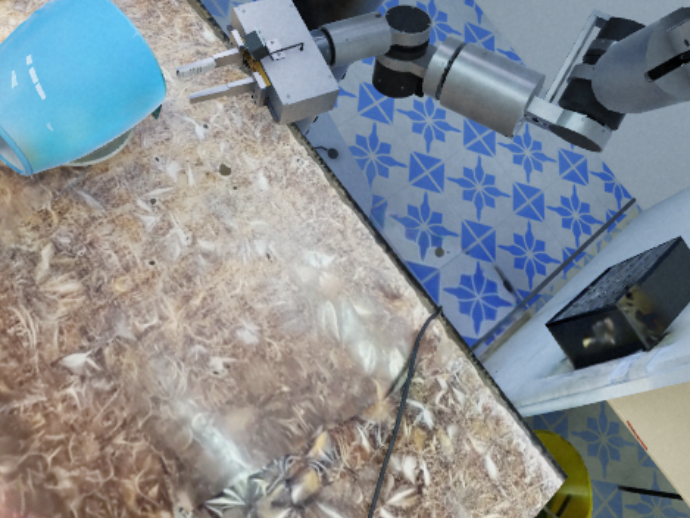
proximity winner point <623, 111> vs the black box near <626, 323>: point <623, 111>
camera-to-point <193, 152> distance (centimeters): 86.5
estimated 3D distance, point <651, 434> to point <390, 373> (centimeters): 74.7
proximity winner point <651, 434> vs point <390, 373>: point <390, 373>
distance from camera to point <521, 293> (centimeters): 225.0
line length point <144, 495> to the black box near <626, 323> (centimeters): 92.5
point <144, 495> observed depth (centimeters): 70.9
point <150, 277> camera depth (centimeters): 78.9
